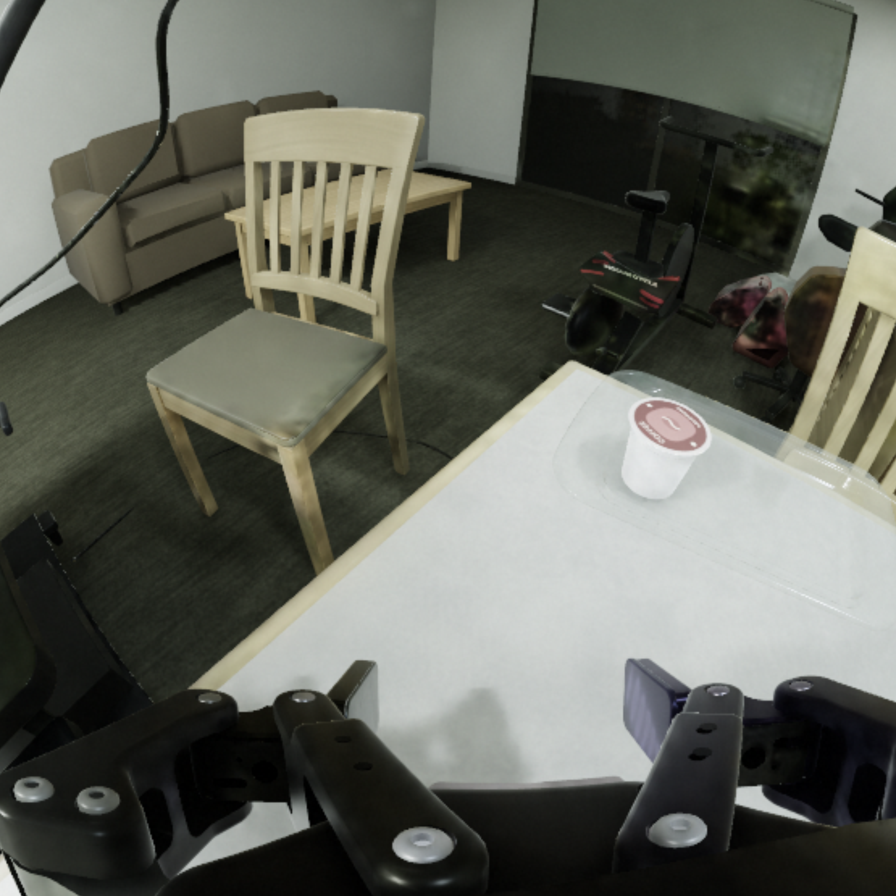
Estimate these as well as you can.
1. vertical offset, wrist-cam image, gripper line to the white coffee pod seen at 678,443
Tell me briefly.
About 91 millimetres up.
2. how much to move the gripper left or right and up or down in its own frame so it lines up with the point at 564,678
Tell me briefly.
You'd move 31 millimetres to the right and 22 millimetres down.
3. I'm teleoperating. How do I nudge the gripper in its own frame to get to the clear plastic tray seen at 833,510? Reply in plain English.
240 millimetres to the right, 50 millimetres up and 146 millimetres forward in the hand's frame.
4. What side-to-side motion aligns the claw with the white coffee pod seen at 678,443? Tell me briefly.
Best guess: 101 millimetres to the right.
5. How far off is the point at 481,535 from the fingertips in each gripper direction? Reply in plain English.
To get to the point at 481,535: 6 millimetres to the left, 43 millimetres up and 123 millimetres forward.
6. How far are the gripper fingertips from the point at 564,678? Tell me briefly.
Estimated at 83 millimetres.
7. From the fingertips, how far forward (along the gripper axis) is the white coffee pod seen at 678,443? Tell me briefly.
Approximately 109 millimetres.
